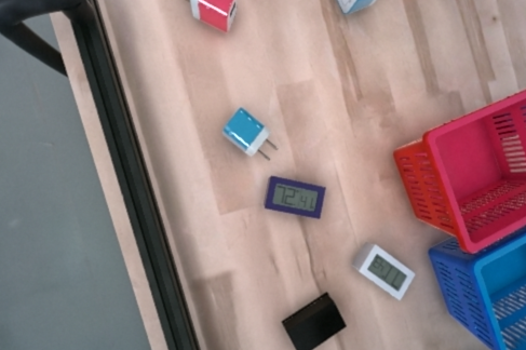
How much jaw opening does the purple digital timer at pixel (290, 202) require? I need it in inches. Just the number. 1.3
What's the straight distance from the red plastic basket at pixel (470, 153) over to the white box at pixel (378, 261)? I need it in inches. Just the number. 6.9
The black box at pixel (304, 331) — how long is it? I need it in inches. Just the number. 2.1
